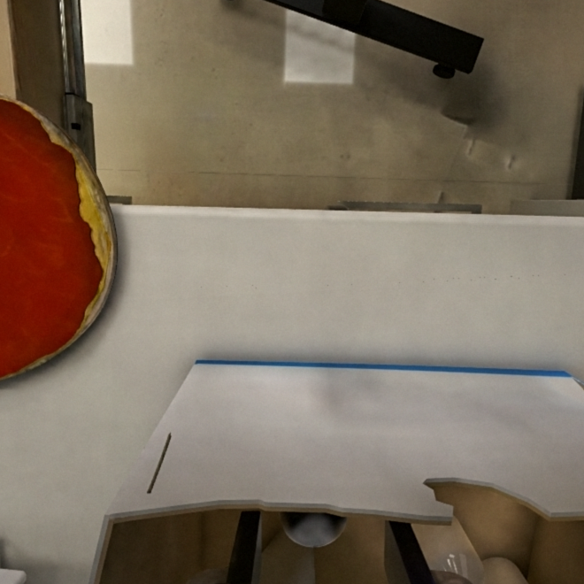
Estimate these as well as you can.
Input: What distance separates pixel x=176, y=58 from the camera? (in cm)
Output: 100.3 centimeters.
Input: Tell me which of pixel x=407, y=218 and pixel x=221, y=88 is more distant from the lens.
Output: Pixel x=221, y=88.
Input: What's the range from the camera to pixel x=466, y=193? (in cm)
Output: 106.6 centimeters.
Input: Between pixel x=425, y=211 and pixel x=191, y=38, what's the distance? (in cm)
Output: 67.5 centimeters.
